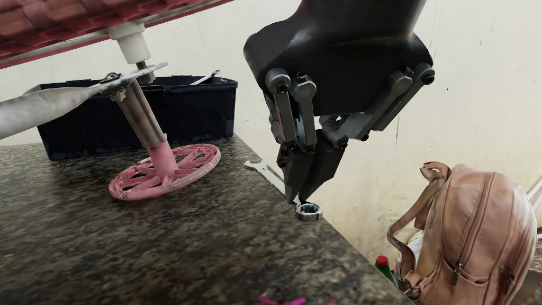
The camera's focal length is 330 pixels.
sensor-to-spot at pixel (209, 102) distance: 56 cm
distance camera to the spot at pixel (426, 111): 115 cm
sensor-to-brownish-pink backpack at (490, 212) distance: 62 cm
